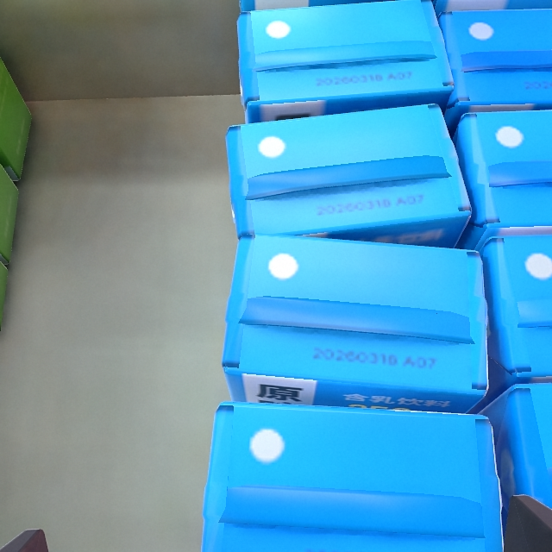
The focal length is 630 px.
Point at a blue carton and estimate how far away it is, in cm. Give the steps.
Position in the image: (394, 185)
Endpoints: (230, 198), (461, 173)
Size in pixels = sqrt((461 - 230)^2 + (198 - 173)^2) = 232 px
Physical size: about 6.4 cm
Depth = focal length * physical size / size in pixels = 630 * 6.4 / 232 = 17.4 cm
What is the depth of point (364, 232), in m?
0.170
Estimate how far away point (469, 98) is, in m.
0.189
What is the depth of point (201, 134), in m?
0.313
